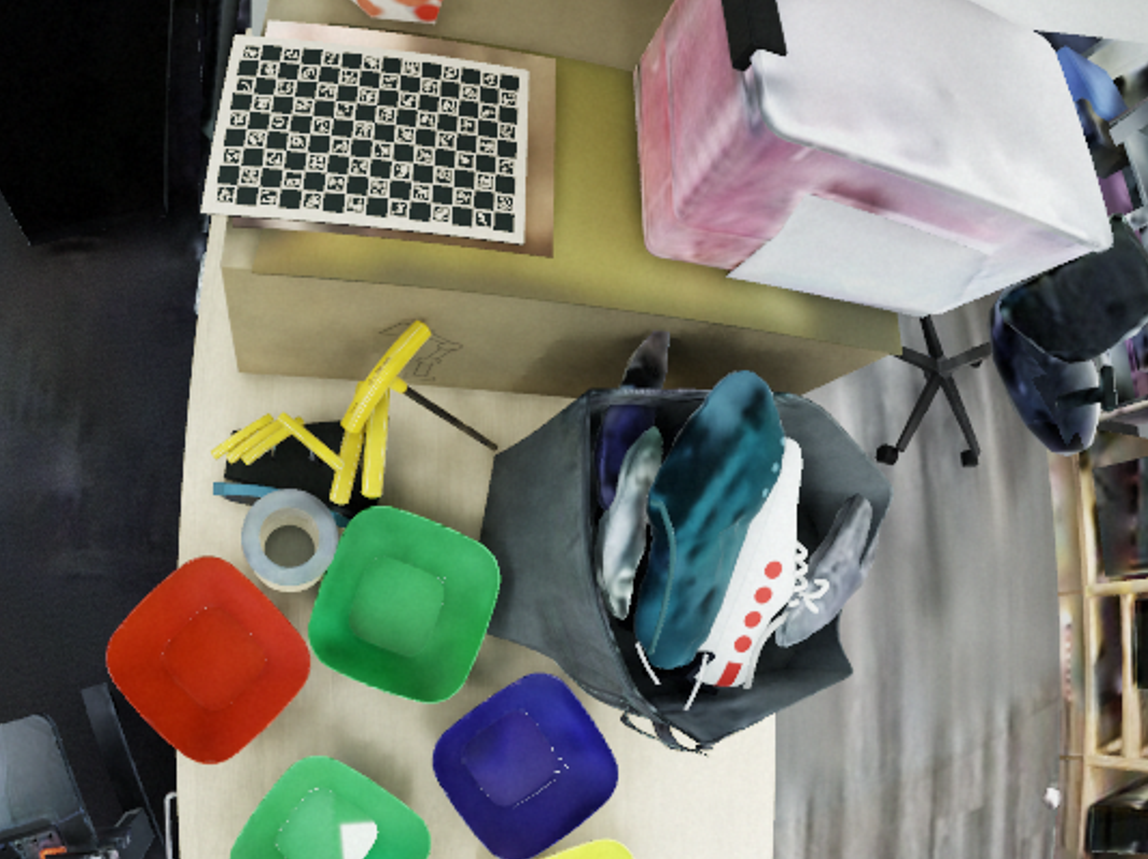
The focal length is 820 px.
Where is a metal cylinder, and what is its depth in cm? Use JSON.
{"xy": [261, 513], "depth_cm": 81.8}
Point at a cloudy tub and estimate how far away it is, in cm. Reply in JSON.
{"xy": [877, 130], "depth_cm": 55.6}
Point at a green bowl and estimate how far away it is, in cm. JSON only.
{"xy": [341, 819], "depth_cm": 92.5}
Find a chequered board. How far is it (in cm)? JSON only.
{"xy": [294, 93], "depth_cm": 70.1}
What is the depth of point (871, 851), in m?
2.095
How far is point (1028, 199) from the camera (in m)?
0.602
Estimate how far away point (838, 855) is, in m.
2.064
